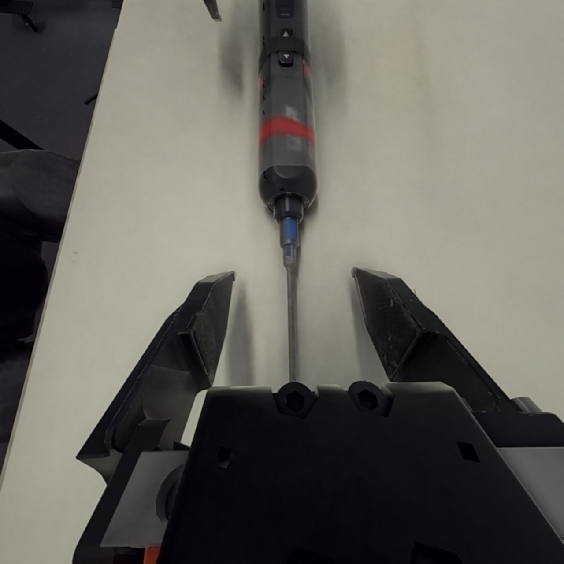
Q1. What depth does the camera see the electric screwdriver at (285, 88) at?
(1) 10.8 cm
(2) 2.9 cm
(3) 4.5 cm
(4) 6.9 cm
A1. (1)

Q2. How far is pixel (348, 242) from me, looking through this camera?
(1) 3.4 cm
(2) 25.1 cm
(3) 12.9 cm
(4) 6.6 cm
A2. (3)

Q3. Pixel (225, 283) or pixel (97, 368), which one's closer?
(1) pixel (225, 283)
(2) pixel (97, 368)
A3. (1)

Q4. Which is nearer to us in this shot, pixel (346, 192) or pixel (225, 299)?
(1) pixel (346, 192)
(2) pixel (225, 299)
A4. (2)

Q5. Please verify whether the lens is less than 8 cm from pixel (92, 161).
(1) Yes
(2) No
A5. (2)

Q6. Need depth of pixel (195, 27) from the camera.
(1) 7.0 cm
(2) 15.3 cm
A6. (2)

Q7. Please give distance of the electric screwdriver at (285, 88) from pixel (97, 368).
(1) 18.6 cm
(2) 11.6 cm
A7. (1)

